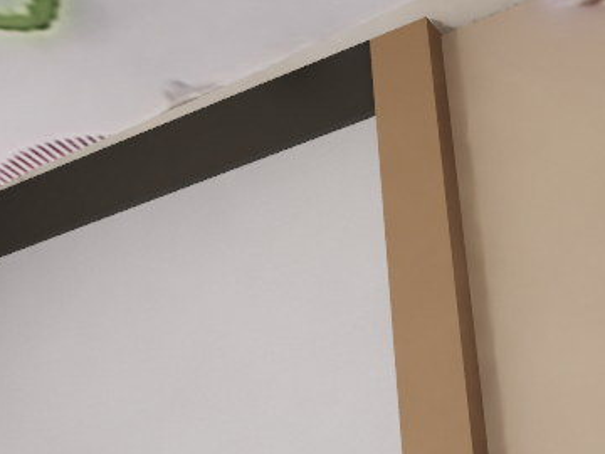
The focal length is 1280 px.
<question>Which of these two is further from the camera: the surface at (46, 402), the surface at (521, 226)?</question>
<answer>The surface at (46, 402).</answer>
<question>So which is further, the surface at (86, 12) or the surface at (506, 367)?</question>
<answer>The surface at (506, 367).</answer>
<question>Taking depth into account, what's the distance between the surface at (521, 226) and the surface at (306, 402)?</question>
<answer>About 1.0 feet.</answer>
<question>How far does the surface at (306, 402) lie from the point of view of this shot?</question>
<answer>About 4.5 feet.</answer>
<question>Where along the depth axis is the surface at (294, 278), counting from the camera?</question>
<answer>About 4.7 feet.</answer>
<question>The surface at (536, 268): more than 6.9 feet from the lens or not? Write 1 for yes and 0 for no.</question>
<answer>0</answer>
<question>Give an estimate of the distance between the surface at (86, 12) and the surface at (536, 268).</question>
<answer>About 3.4 feet.</answer>
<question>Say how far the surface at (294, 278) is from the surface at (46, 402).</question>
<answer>About 1.2 feet.</answer>
